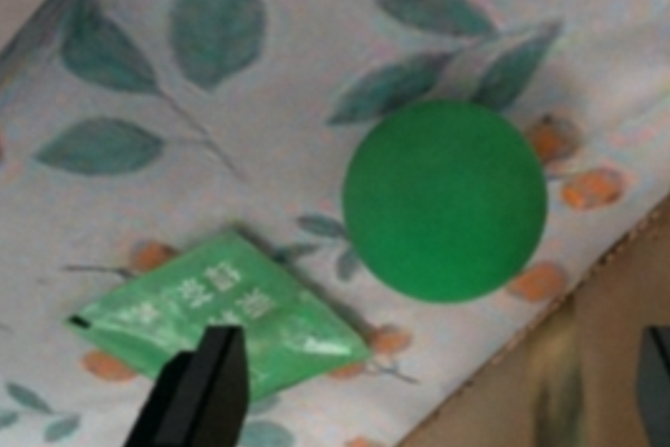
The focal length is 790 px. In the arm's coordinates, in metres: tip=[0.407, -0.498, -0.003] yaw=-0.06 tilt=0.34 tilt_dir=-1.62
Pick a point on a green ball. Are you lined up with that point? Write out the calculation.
Green ball: pixel (451, 195)
Spot straight below the gripper: (441, 193)
Error right in the picture ≈ 0.003 m
Error up in the picture ≈ -0.001 m
Picture right, in the arm's axes = (cos(yaw), sin(yaw)) = (cos(-0.06), sin(-0.06)) = (0.998, -0.060)
Picture up, in the arm's axes = (-sin(yaw), cos(yaw)) = (0.060, 0.998)
Move = error right × picture right + error up × picture up = 0.003 × (0.998, -0.060) + (-0.001) × (0.060, 0.998) = (0.003, -0.001) m
New position = tip + move = (0.407, -0.498) + (0.003, -0.001) = (0.410, -0.499) m
Distance to move = √(0.003² + (-0.001)²) = 0.003 m
Lined up (within 0.02 m)? 0.003 < 0.02, so yes
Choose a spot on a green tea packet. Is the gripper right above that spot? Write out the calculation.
Green tea packet: pixel (302, 349)
Spot straight below the gripper: (441, 193)
Error right in the picture ≈ -0.057 m
Error up in the picture ≈ -0.136 m
Picture right, in the arm's axes = (cos(yaw), sin(yaw)) = (cos(-0.06), sin(-0.06)) = (0.998, -0.060)
Picture up, in the arm's axes = (-sin(yaw), cos(yaw)) = (0.060, 0.998)
Move = error right × picture right + error up × picture up = -0.057 × (0.998, -0.060) + (-0.136) × (0.060, 0.998) = (-0.065, -0.132) m
New position = tip + move = (0.407, -0.498) + (-0.065, -0.132) = (0.342, -0.630) m
Distance to move = √((-0.065)² + (-0.132)²) = 0.147 m
Lined up (within 0.02 m)? 0.147 ≥ 0.02, so no
